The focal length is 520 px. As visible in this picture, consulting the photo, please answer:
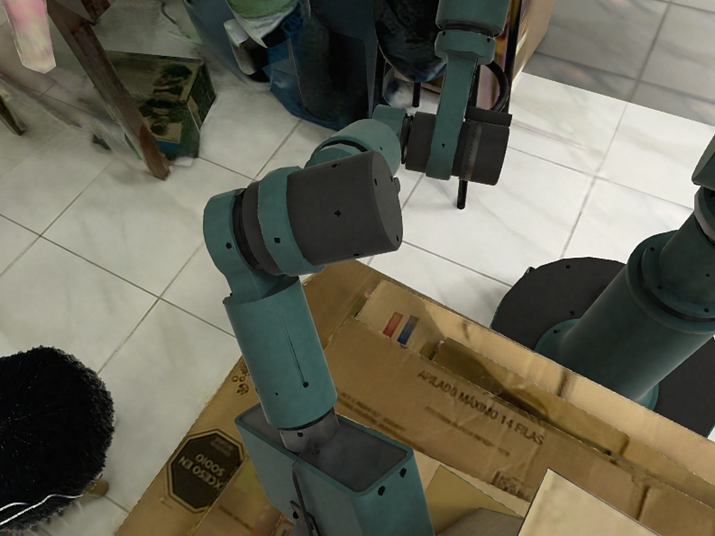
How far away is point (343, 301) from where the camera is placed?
662 mm

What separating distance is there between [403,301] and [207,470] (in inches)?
10.94

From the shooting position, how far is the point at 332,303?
2.170 feet

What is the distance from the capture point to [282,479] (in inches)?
13.57

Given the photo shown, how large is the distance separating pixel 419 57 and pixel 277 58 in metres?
0.667

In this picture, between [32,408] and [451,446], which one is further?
[32,408]

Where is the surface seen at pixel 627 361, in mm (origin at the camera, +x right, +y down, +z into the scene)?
(428, 149, 822)

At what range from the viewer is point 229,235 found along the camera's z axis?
0.274 m

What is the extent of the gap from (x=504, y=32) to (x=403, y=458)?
1.583m

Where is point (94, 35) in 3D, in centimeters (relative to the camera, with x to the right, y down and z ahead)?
(-66.6, -58.8, 134.2)

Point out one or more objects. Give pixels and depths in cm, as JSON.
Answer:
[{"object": "black fluffy round stool", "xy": [6, 445], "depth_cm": 99.8}]

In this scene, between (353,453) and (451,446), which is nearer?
(353,453)

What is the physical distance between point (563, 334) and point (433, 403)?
678 mm

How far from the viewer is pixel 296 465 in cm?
31.1

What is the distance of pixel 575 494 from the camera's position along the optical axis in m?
0.212

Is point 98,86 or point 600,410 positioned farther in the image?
point 98,86

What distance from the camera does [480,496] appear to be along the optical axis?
0.382 metres

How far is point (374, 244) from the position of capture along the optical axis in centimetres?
26.0
